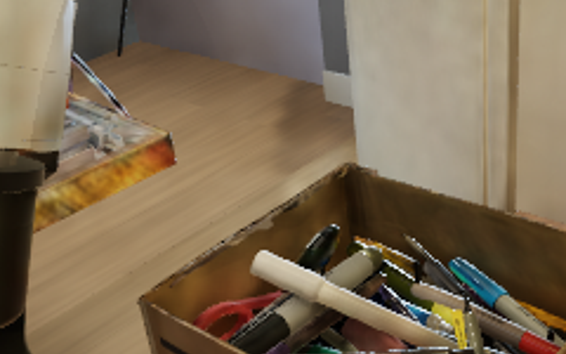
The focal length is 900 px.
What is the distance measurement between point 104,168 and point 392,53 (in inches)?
14.19

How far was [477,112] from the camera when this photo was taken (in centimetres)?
72.8

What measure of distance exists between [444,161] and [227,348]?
1.197 ft

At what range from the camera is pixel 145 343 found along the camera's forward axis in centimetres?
188.0

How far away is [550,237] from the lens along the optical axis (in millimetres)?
542

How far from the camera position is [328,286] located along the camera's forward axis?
0.55 meters

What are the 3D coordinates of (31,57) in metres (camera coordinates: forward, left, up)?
(0.260, 0.070, 0.033)

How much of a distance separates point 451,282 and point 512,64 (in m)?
0.21

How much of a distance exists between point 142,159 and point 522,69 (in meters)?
0.46

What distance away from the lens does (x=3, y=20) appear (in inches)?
9.86

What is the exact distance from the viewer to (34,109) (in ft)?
0.86

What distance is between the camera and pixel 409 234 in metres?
0.63

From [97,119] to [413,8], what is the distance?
0.41 metres

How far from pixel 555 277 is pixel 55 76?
1.248ft

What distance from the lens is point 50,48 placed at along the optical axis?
267mm

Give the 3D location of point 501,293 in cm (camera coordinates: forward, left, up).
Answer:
(56.1, -14.0, -7.5)

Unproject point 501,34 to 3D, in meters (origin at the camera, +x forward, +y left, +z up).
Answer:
(0.690, -0.169, 0.110)

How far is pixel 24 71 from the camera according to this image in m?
0.26
